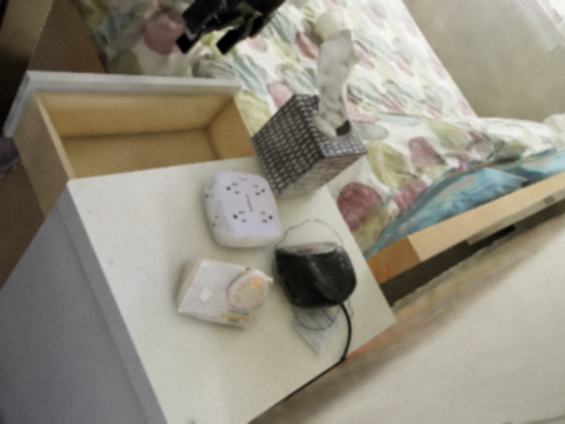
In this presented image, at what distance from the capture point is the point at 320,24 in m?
1.71

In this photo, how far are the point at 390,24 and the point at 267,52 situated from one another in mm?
865

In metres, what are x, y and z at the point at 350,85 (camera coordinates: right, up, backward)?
(0.236, 0.439, -1.675)

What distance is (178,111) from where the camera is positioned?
0.92 m

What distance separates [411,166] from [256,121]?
0.42m

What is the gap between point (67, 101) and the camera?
0.75m

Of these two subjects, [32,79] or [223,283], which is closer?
[223,283]

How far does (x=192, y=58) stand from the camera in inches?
51.28

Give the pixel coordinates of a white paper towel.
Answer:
[333,95]

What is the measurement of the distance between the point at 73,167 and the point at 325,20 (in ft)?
3.85

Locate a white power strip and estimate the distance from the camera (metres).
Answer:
(241,209), 0.694 metres

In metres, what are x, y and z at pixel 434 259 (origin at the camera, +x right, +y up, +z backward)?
(0.725, -0.227, -2.271)

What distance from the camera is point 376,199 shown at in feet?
3.36

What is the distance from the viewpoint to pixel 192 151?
993 millimetres

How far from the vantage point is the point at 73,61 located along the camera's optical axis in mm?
1566

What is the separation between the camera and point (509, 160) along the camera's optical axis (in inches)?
59.98

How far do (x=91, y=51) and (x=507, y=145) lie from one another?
55.35 inches

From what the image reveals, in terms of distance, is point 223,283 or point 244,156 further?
point 244,156

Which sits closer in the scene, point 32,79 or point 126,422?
point 126,422
